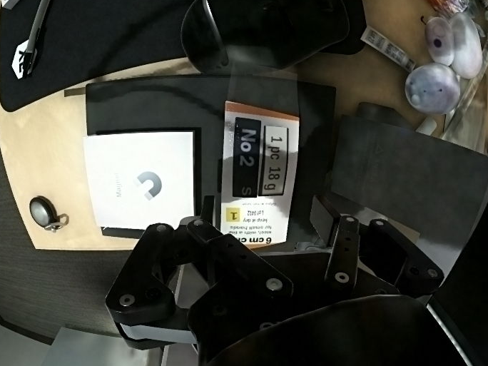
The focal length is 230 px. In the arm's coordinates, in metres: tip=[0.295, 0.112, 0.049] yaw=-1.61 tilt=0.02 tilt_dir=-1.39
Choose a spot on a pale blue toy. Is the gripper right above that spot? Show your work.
Pale blue toy: at (430, 90)
Going straight down, the gripper lands at: (260, 195)
Gap right in the image ≈ 0.161 m
Gap up in the image ≈ 0.108 m
Image right, in the arm's axes = (cos(yaw), sin(yaw)) = (cos(-1.61), sin(-1.61)) = (-0.039, -0.999)
Image up, in the arm's axes = (-sin(yaw), cos(yaw)) = (0.999, -0.039)
Move = gap right · image right + gap up · image up = 0.161 · (-0.039, -0.999) + 0.108 · (0.999, -0.039) = (0.102, -0.165) m
Target = tip + move = (0.295, 0.112) + (0.102, -0.165) = (0.397, -0.053) m
Distance to move = √(0.102² + (-0.165)²) = 0.194 m
Lined up (within 0.02 m)? 0.194 ≥ 0.02, so no
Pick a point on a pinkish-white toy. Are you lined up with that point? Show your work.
Pinkish-white toy: at (445, 50)
Going straight down, the gripper lands at: (260, 195)
Gap right in the image ≈ 0.186 m
Gap up in the image ≈ 0.156 m
Image right, in the arm's axes = (cos(yaw), sin(yaw)) = (cos(-1.61), sin(-1.61)) = (-0.039, -0.999)
Image up, in the arm's axes = (-sin(yaw), cos(yaw)) = (0.999, -0.039)
Move = gap right · image right + gap up · image up = 0.186 · (-0.039, -0.999) + 0.156 · (0.999, -0.039) = (0.149, -0.192) m
Target = tip + move = (0.295, 0.112) + (0.149, -0.192) = (0.444, -0.080) m
Distance to move = √(0.149² + (-0.192)²) = 0.243 m
Lined up (within 0.02 m)? 0.243 ≥ 0.02, so no
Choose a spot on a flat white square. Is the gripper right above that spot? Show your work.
Flat white square: at (120, 192)
Going straight down, the gripper lands at: (260, 195)
Gap right in the image ≈ -0.116 m
Gap up in the image ≈ 0.004 m
Image right, in the arm's axes = (cos(yaw), sin(yaw)) = (cos(-1.61), sin(-1.61)) = (-0.039, -0.999)
Image up, in the arm's axes = (-sin(yaw), cos(yaw)) = (0.999, -0.039)
Move = gap right · image right + gap up · image up = -0.116 · (-0.039, -0.999) + 0.004 · (0.999, -0.039) = (0.009, 0.116) m
Target = tip + move = (0.295, 0.112) + (0.009, 0.116) = (0.304, 0.228) m
Distance to move = √(0.009² + 0.116²) = 0.116 m
Lined up (within 0.02 m)? 0.116 ≥ 0.02, so no
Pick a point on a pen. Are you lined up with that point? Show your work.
Pen: at (31, 52)
Going straight down, the gripper lands at: (260, 195)
Gap right in the image ≈ -0.225 m
Gap up in the image ≈ 0.144 m
Image right, in the arm's axes = (cos(yaw), sin(yaw)) = (cos(-1.61), sin(-1.61)) = (-0.039, -0.999)
Image up, in the arm's axes = (-sin(yaw), cos(yaw)) = (0.999, -0.039)
Move = gap right · image right + gap up · image up = -0.225 · (-0.039, -0.999) + 0.144 · (0.999, -0.039) = (0.153, 0.219) m
Target = tip + move = (0.295, 0.112) + (0.153, 0.219) = (0.448, 0.331) m
Distance to move = √(0.153² + 0.219²) = 0.267 m
Lined up (within 0.02 m)? 0.267 ≥ 0.02, so no
